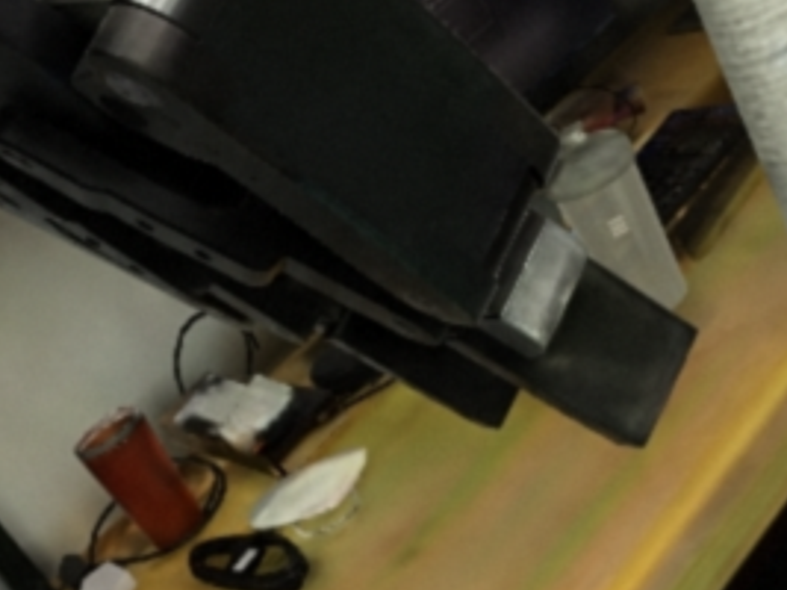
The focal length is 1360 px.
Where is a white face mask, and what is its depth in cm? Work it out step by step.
Pixel: (305, 502)
Edges: (258, 527), (359, 477)
Apparent size = sqrt((359 - 258)**2 + (527 - 477)**2) = 113 px
Physical size ~ 12.4 cm
Distance from the camera = focal length * physical size / apparent size = 1360 * 12.4 / 113 = 149.2 cm
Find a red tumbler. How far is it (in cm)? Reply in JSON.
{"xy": [122, 470], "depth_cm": 150.7}
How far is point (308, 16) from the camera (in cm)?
14.6
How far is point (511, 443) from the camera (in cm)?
139.4
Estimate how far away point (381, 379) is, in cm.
167.1
